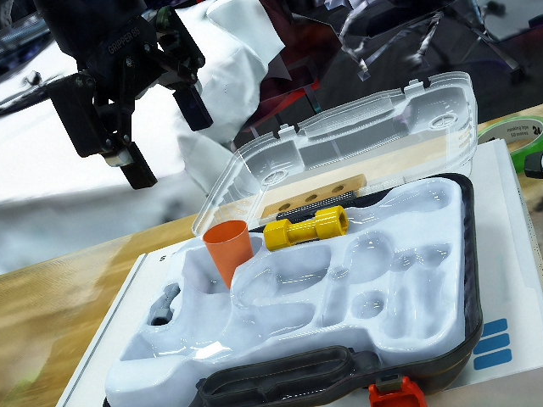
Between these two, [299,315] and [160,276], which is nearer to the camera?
[299,315]

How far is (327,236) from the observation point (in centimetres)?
61.7

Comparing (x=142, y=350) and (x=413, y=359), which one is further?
(x=142, y=350)

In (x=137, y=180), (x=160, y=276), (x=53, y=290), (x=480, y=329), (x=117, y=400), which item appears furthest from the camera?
(x=53, y=290)

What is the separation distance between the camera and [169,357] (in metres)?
0.546

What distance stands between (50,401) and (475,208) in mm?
568

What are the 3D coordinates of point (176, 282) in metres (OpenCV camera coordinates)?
(-0.082, 0.069, 0.655)

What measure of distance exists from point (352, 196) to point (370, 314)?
168 mm

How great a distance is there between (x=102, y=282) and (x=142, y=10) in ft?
2.158

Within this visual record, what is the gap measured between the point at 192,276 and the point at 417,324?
255 millimetres

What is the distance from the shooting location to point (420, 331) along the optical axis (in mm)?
477

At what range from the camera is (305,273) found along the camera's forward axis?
24.52 inches

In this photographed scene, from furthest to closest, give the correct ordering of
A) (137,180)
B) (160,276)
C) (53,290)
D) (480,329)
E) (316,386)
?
(53,290), (160,276), (137,180), (316,386), (480,329)

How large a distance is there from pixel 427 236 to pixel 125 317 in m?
0.345

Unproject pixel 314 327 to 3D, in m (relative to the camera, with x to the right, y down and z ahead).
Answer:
(0.029, 0.085, 0.512)

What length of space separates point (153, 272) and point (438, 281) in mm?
390

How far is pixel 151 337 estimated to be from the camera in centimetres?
60.5

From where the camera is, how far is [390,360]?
479mm

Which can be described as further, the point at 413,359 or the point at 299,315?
the point at 299,315

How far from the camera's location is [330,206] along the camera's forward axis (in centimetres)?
67.2

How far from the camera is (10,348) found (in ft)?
3.574

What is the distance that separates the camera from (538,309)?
1.647 feet

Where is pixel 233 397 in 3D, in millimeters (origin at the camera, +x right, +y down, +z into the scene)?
(-25, 130, 504)
